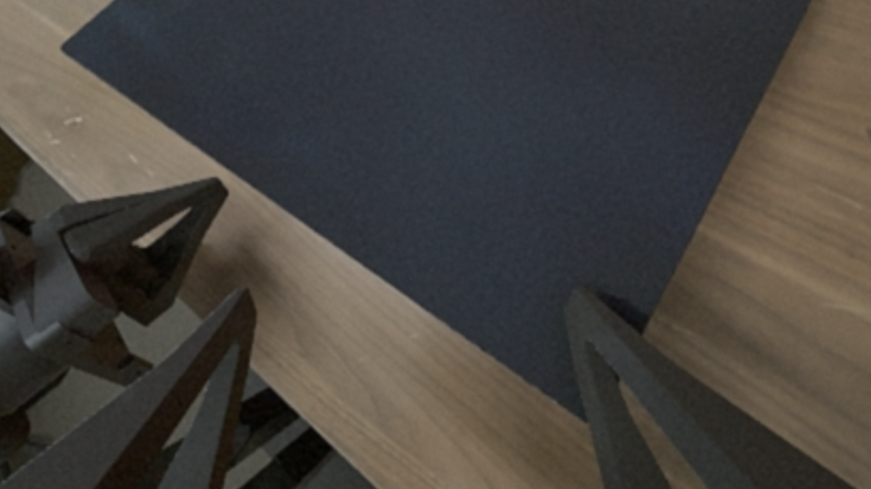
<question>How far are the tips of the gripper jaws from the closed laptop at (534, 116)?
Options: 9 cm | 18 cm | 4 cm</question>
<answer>9 cm</answer>
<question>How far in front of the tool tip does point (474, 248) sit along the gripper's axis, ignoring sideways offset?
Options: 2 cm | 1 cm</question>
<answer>2 cm</answer>
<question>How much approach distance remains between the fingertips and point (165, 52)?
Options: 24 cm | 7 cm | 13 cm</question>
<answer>13 cm</answer>
